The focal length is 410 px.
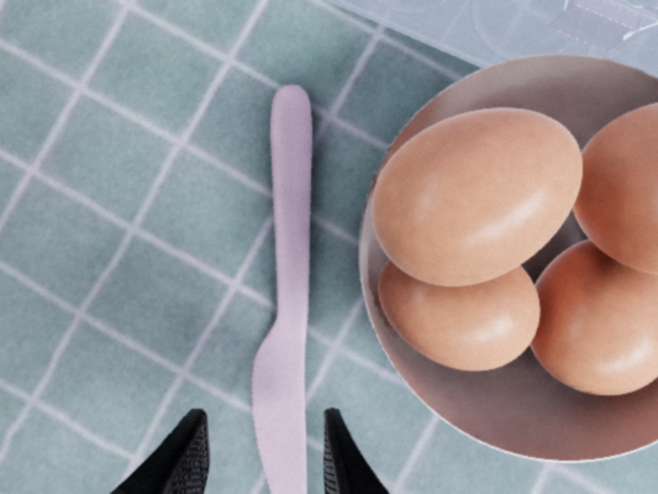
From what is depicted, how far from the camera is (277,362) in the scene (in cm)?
15.8

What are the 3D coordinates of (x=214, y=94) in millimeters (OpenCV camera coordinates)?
(-47, -62, 163)

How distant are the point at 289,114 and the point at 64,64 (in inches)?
3.78

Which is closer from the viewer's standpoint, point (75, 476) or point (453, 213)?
point (453, 213)

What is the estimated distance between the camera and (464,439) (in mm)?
165

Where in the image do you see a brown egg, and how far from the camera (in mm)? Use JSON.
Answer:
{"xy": [449, 199], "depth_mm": 92}

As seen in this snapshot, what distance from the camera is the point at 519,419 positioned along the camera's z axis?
0.137 m

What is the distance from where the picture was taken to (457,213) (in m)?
0.092

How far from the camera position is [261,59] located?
165mm

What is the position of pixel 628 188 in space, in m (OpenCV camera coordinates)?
(0.073, -0.014, 0.105)

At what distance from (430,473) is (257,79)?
172mm

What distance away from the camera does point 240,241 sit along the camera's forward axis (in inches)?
6.38

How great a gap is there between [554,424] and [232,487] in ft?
0.390

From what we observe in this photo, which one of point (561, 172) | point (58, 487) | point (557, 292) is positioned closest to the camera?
point (561, 172)

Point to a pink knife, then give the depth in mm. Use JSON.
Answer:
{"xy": [269, 379], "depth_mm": 158}

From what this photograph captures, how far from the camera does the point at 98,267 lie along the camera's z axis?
0.158m

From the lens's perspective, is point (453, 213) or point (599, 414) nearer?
point (453, 213)

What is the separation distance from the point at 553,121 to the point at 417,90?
8.3 cm

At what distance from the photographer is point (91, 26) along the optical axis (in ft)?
0.529
